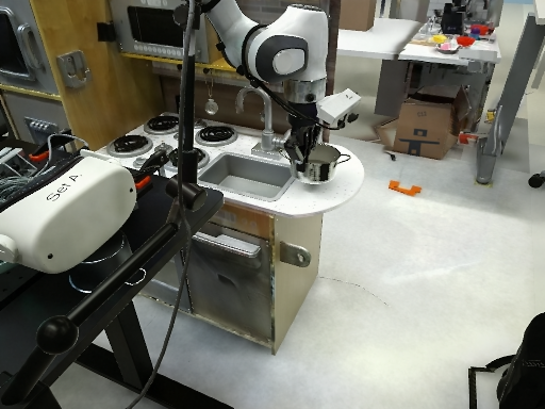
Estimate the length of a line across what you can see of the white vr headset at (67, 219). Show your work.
Real size ~ 11.1 cm
Endpoints: (41, 181), (91, 254)
Size in pixels = sqrt((91 - 41)**2 + (254 - 181)**2) = 88 px
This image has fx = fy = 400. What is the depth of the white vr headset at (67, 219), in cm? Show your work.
Distance from the camera = focal length * real size / size in pixels = 400 * 11.1 / 88 = 50.5 cm
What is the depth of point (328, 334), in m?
1.345
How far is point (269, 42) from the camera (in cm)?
71.5
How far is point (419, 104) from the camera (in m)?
2.171
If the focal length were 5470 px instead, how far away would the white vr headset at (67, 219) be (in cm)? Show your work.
Distance from the camera = focal length * real size / size in pixels = 5470 * 11.1 / 88 = 690.0 cm
